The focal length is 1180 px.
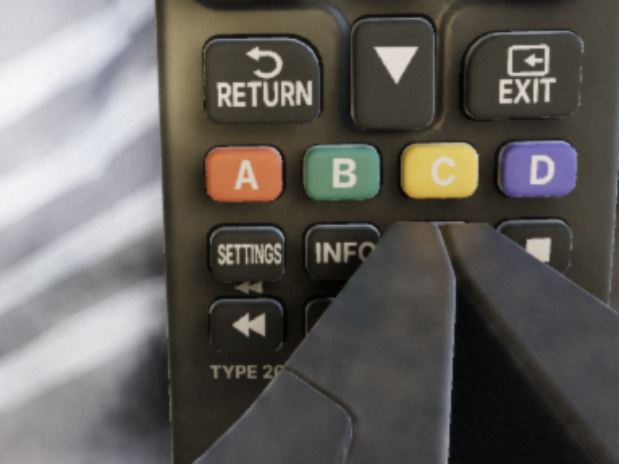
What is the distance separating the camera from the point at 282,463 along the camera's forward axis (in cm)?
6.3

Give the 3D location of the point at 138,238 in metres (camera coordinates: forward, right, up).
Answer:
(0.128, -0.019, -0.001)

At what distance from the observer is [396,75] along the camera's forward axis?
10.5 cm

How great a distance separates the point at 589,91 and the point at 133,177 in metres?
0.047

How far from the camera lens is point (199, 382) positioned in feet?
0.373

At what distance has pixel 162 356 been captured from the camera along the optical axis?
12.9 cm

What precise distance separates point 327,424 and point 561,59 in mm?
51

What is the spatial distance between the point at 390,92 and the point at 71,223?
0.038 meters

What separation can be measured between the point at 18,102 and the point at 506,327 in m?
0.054

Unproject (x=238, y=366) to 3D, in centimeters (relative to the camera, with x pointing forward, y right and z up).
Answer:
(11.3, -0.7, -1.3)

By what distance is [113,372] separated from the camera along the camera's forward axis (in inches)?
5.01

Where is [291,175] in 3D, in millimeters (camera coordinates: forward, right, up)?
(108, -2, 5)

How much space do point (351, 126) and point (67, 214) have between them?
0.033m

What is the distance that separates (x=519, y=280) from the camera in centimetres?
9.1

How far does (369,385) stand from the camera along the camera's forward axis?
2.86 inches

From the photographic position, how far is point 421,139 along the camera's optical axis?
4.25 inches

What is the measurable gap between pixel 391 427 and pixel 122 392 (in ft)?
0.215

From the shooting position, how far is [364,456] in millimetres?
64
